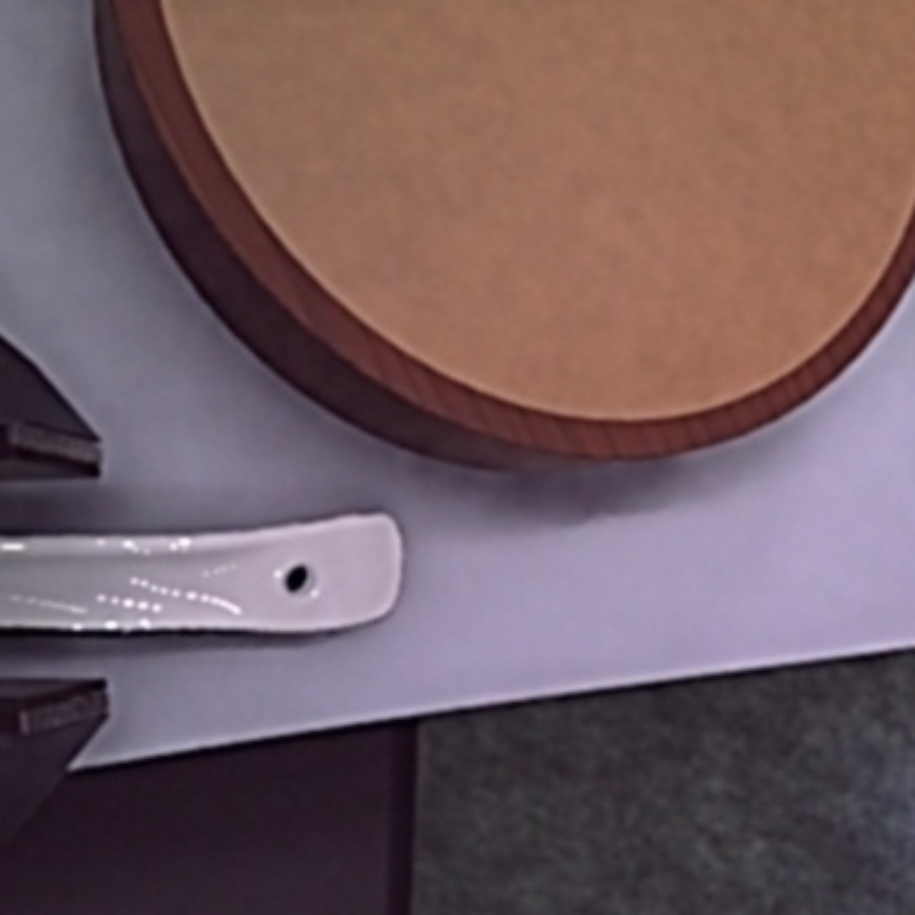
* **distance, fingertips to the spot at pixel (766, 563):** 13.5 cm
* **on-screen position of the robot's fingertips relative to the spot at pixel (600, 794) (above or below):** above
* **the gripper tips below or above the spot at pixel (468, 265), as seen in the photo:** below
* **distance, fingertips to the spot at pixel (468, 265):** 7.9 cm
